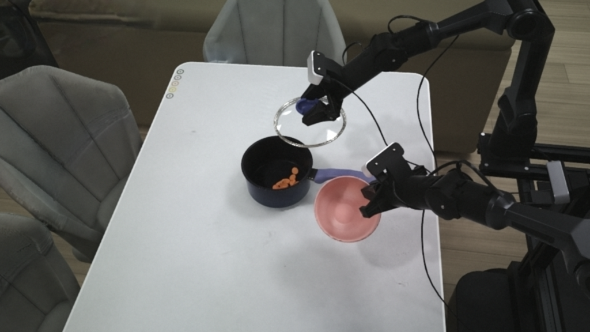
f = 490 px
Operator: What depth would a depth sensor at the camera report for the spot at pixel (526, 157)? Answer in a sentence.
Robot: The spot at pixel (526, 157) has a depth from the camera of 4.0 ft.
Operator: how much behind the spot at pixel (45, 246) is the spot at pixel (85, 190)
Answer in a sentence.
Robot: Compared with the spot at pixel (45, 246), the spot at pixel (85, 190) is farther from the lens by 1.0 ft.
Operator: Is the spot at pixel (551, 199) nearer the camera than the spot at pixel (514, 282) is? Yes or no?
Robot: Yes
